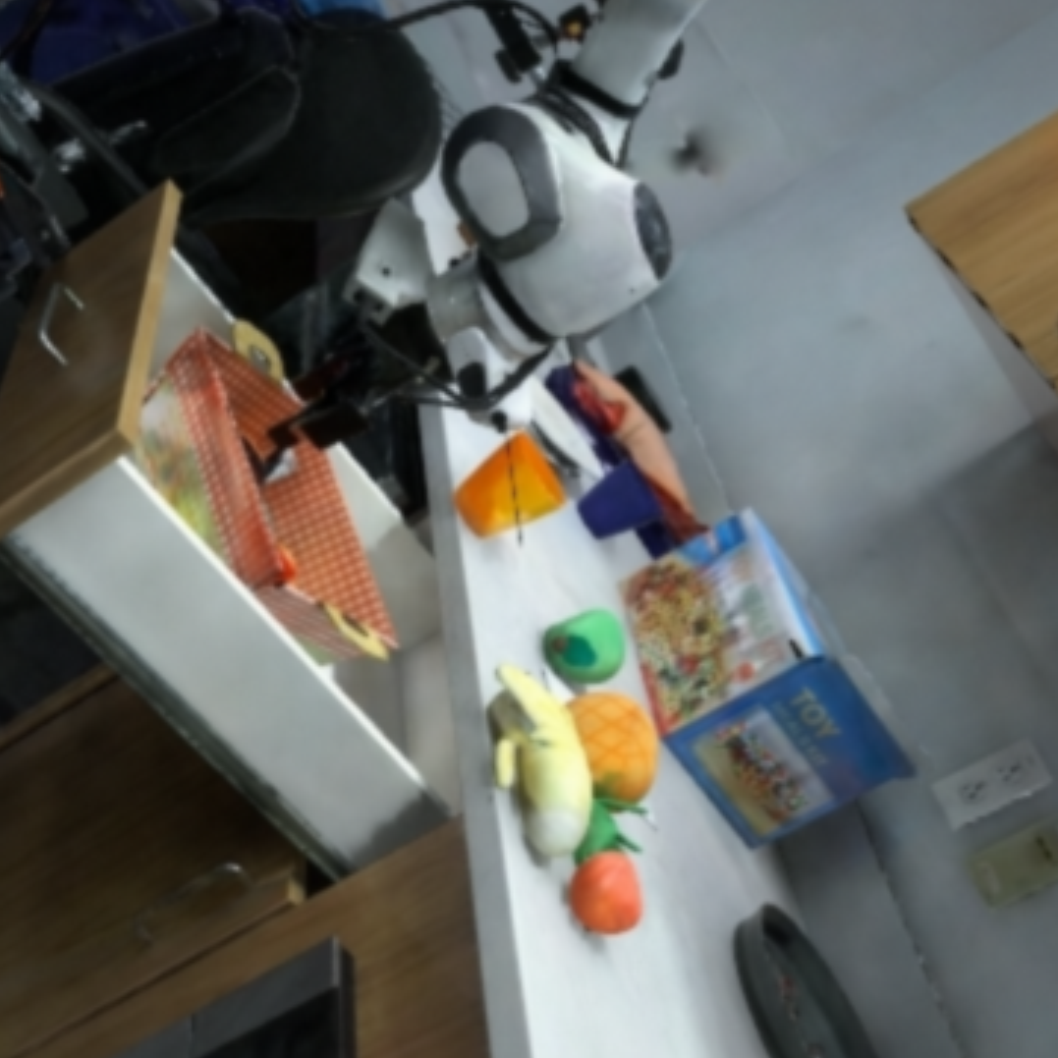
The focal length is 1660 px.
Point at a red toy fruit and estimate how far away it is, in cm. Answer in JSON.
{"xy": [593, 891], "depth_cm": 113.7}
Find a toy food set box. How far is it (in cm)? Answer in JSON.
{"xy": [729, 599], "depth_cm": 176.2}
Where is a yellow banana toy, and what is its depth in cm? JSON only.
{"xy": [526, 755], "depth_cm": 118.5}
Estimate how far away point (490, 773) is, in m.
1.185
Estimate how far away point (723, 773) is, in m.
1.683
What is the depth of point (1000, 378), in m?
2.208
